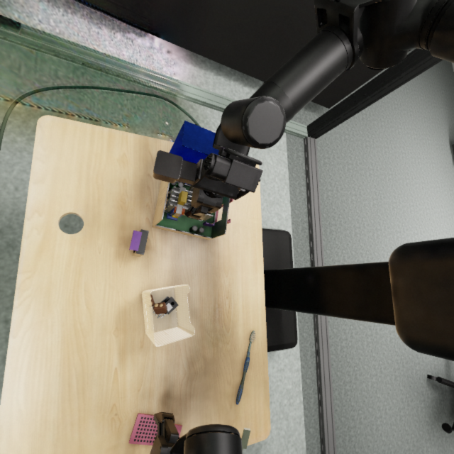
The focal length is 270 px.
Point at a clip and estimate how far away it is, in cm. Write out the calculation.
Position in the image: (179, 210)
Edge pixels: (176, 217), (185, 188)
Span in the image = sqrt((185 - 176)**2 + (217 - 188)**2) = 30 px
True span ~ 7.4 cm
Depth = focal length * true span / span in the image = 270 * 7.4 / 30 = 66.6 cm
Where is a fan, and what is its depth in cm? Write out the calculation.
Position in the image: (136, 238)
Edge pixels: (135, 255), (141, 229)
Span in the image = sqrt((141 - 135)**2 + (255 - 229)**2) = 27 px
True span ~ 6.2 cm
Depth = focal length * true span / span in the image = 270 * 6.2 / 27 = 62.0 cm
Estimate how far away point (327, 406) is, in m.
1.503
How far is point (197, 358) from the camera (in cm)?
67.6
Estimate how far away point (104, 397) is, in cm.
57.3
